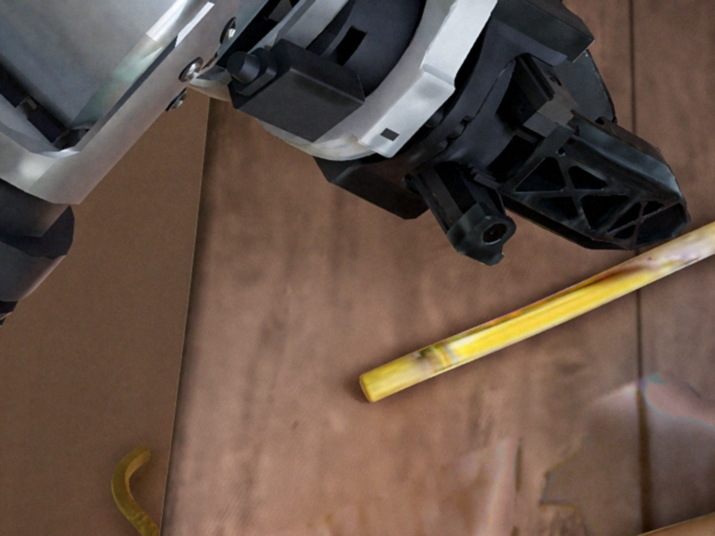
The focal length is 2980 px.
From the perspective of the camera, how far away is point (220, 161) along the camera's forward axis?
0.83m

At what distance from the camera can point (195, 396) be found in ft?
2.58

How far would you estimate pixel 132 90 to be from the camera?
0.57 metres

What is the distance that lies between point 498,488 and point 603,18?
0.525 ft

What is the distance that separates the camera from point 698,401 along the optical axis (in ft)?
2.50

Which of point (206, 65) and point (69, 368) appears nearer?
point (206, 65)

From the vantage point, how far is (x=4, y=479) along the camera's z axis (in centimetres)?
105.1

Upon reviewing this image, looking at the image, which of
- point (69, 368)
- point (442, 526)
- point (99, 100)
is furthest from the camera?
point (69, 368)

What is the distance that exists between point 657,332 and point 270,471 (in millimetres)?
107

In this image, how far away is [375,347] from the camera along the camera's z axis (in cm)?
78.6

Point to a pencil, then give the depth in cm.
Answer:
(443, 349), 77.2 cm

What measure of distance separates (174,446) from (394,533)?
6.6 cm

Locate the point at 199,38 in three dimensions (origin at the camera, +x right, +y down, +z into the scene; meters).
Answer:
(-0.030, -0.044, 0.568)

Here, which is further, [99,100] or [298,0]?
[298,0]

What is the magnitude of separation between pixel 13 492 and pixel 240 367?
0.28 metres

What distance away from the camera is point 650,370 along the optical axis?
2.523ft

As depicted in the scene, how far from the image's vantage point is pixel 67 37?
555mm

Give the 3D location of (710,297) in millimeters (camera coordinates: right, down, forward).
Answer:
(92, 8, 780)
